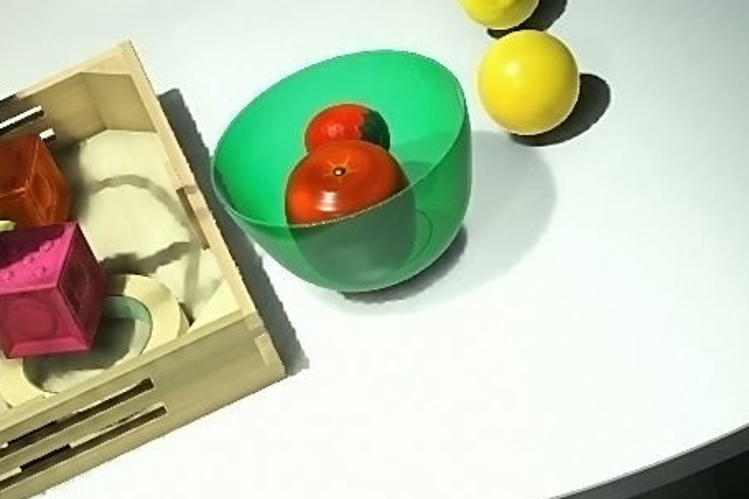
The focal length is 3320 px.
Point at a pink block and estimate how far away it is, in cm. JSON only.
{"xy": [43, 279], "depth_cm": 185.4}
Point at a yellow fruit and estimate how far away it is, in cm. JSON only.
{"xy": [512, 96], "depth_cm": 188.8}
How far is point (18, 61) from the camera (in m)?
2.16
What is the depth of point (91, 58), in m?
2.03
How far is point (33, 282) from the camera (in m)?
1.85
